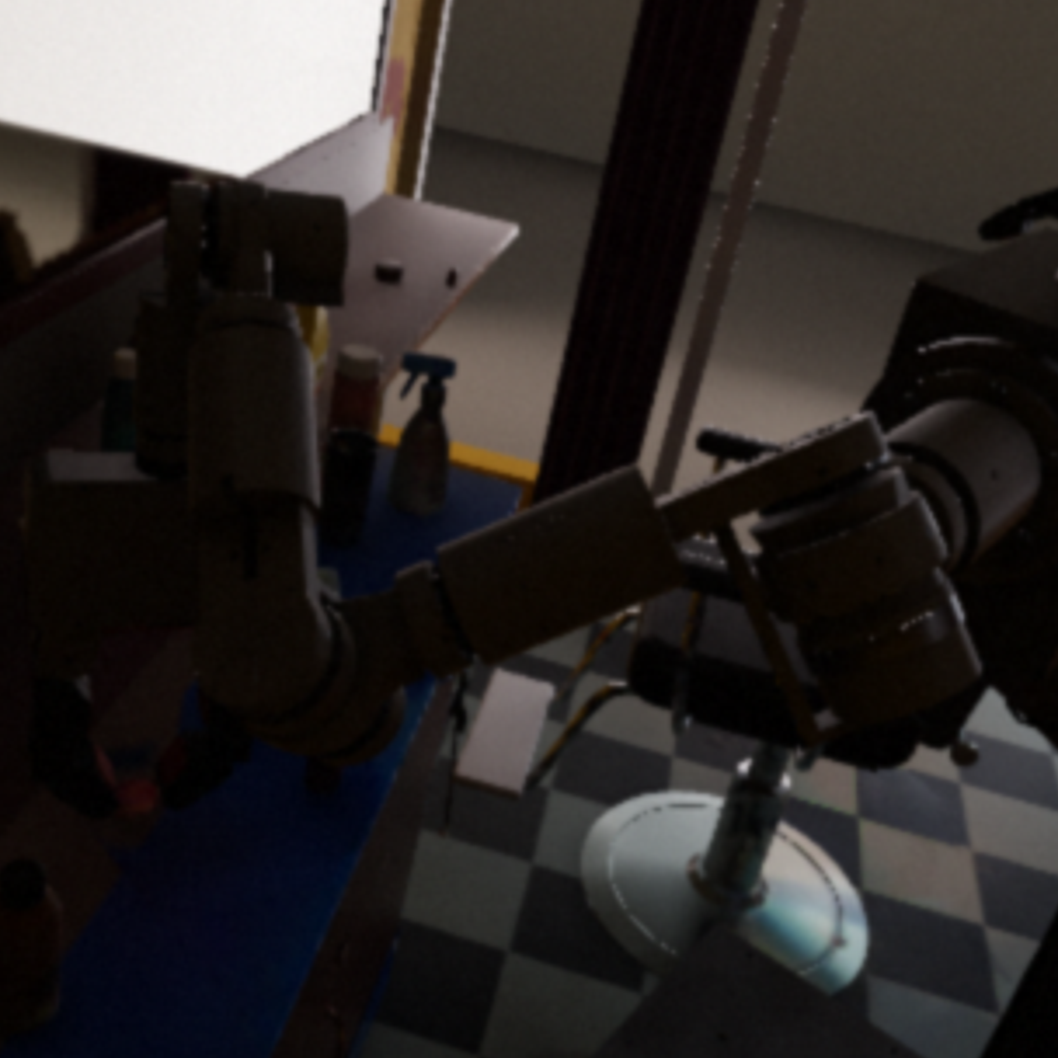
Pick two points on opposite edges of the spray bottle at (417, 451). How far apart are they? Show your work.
Actual size ≈ 12.3 cm
Edge pixels: (417, 410), (417, 514)
Apparent size = 514 - 410 = 104 px
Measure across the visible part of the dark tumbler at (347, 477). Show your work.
Actual size ≈ 13.5 cm
Edge pixels: (339, 549), (354, 428)
Apparent size = √((354 - 339)² + (549 - 428)²) = 122 px
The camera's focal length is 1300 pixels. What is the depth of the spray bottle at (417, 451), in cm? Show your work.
Distance = focal length · actual size / apparent size = 1300 · 12.3 / 104 = 153.8 cm
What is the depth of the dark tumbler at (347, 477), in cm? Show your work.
Distance = focal length · actual size / apparent size = 1300 · 13.5 / 122 = 143.9 cm
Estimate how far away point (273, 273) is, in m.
0.797
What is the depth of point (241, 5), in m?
1.793
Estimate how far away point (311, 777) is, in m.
1.087
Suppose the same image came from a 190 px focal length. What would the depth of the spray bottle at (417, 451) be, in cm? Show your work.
Distance = focal length · actual size / apparent size = 190 · 12.3 / 104 = 22.5 cm
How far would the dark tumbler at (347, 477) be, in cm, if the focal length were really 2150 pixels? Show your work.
Distance = focal length · actual size / apparent size = 2150 · 13.5 / 122 = 237.9 cm
